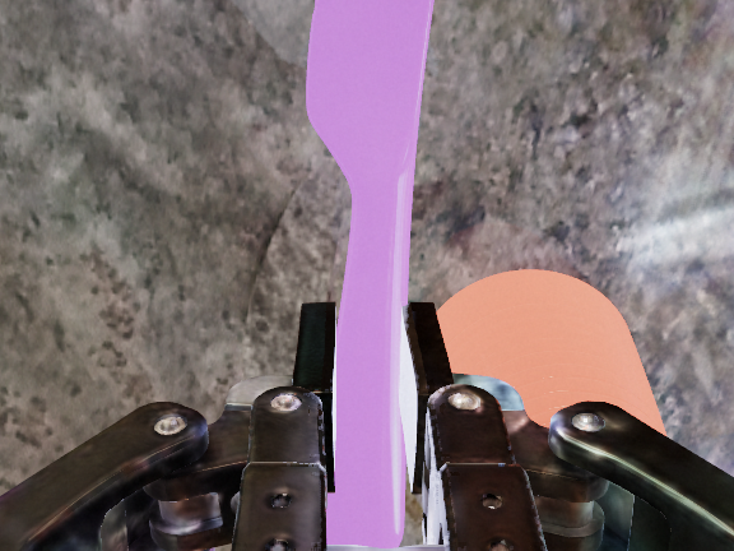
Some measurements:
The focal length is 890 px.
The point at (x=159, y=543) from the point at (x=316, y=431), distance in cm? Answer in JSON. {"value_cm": 3.2}
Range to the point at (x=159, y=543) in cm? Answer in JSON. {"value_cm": 14.2}
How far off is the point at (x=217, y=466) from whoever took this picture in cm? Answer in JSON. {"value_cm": 13.7}
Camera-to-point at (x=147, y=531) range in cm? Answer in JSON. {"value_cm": 14.8}
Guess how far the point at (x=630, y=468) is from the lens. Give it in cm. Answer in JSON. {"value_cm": 13.0}
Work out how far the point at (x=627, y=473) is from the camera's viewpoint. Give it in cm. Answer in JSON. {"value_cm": 13.0}
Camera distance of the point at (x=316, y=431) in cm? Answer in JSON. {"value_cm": 13.6}
